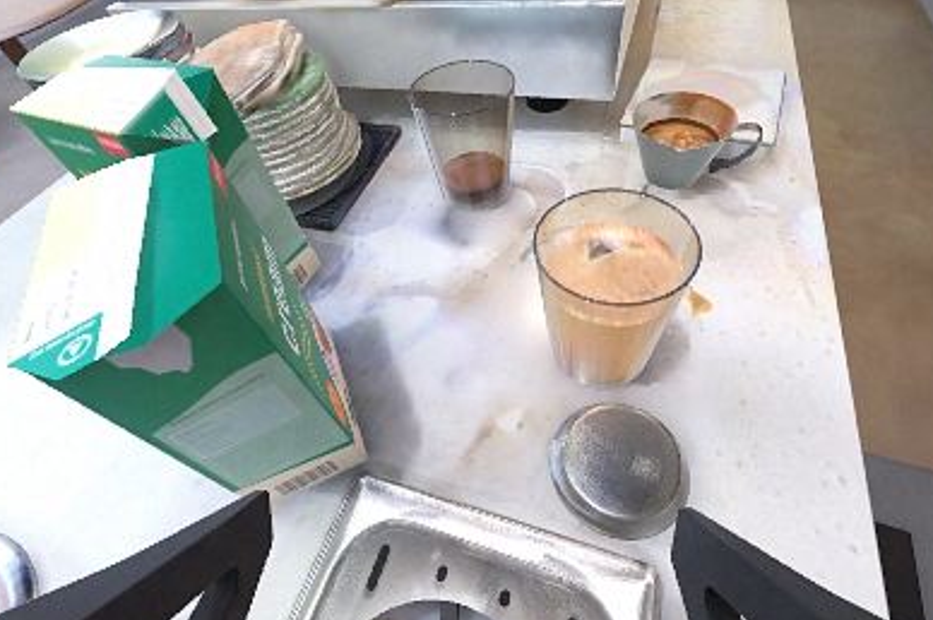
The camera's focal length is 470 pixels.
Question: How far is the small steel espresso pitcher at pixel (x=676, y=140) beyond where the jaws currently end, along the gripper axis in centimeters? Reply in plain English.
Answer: Measured along the approach axis, the fingertips are short of the small steel espresso pitcher at pixel (x=676, y=140) by 30.2 cm.

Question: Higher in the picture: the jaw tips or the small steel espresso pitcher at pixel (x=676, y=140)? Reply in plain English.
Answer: In the picture, the small steel espresso pitcher at pixel (x=676, y=140) appears higher than the jaw tips.

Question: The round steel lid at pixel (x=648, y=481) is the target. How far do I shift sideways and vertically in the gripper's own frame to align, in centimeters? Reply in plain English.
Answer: To center the round steel lid at pixel (x=648, y=481) on the tool axis, the gripper moves 8.4 cm right and 7.6 cm down.

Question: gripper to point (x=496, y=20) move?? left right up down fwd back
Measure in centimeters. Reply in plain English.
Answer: Relative to the gripper's fingertips, point (x=496, y=20) is positioned 1.4 cm right, 18.1 cm up and 33.6 cm forward.

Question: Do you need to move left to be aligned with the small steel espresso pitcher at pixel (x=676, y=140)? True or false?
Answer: False

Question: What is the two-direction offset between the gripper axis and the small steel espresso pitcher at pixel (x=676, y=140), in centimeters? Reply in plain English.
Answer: To center the small steel espresso pitcher at pixel (x=676, y=140) on the tool axis, the gripper moves 15.5 cm right and 8.8 cm up.

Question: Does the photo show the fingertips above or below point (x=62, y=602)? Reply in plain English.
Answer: In the photo, the fingertips are above point (x=62, y=602).

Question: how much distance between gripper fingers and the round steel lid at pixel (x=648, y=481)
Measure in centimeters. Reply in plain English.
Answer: The round steel lid at pixel (x=648, y=481) is located 15.9 cm from the end effector's fingertips.

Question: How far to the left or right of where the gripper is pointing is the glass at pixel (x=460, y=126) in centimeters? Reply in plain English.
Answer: For the fingers to line up with the glass at pixel (x=460, y=126), the hand should shift 1.2 cm left.

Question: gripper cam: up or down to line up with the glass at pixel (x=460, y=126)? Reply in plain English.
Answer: The gripper, to aim squarely at the glass at pixel (x=460, y=126), must move in the image up.

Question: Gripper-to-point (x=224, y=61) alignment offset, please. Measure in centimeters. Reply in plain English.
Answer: The horizontal and vertical correction to target point (x=224, y=61) is 20.4 cm left and 14.9 cm up.

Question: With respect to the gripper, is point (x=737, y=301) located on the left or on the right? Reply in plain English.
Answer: Relative to the end effector, point (x=737, y=301) falls on the right.

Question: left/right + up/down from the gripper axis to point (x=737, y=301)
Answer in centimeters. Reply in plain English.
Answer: The alignment correction needed for point (x=737, y=301) in the gripper's frame is 16.8 cm right and 1.4 cm down.

